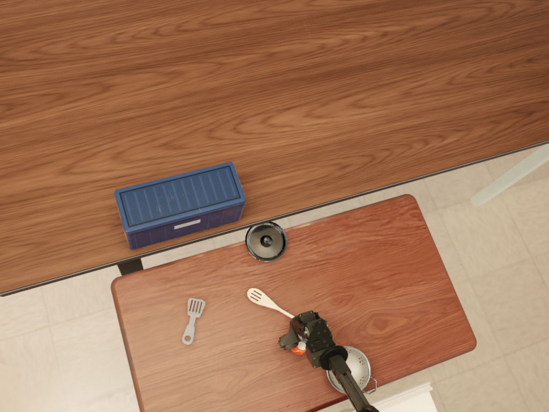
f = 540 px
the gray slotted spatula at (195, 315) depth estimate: 1.15 metres
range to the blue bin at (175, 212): 1.01 metres
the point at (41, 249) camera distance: 1.06 metres
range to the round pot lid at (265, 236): 1.24 metres
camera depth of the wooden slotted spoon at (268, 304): 1.19 metres
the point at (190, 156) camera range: 1.18 metres
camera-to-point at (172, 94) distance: 1.23 metres
